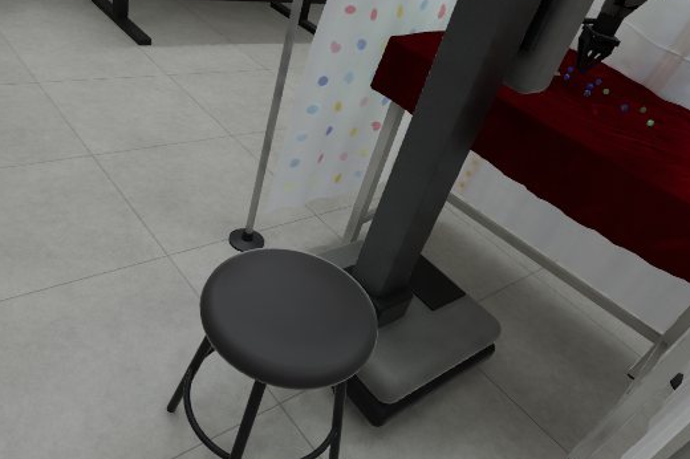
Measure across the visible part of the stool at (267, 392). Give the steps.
Real size ≈ 33.6 cm
Edges: (187, 369), (343, 415)
Apparent size = √((343 - 187)² + (415 - 369)²) = 163 px
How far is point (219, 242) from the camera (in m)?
1.771
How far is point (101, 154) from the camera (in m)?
2.001
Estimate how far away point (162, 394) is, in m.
1.288
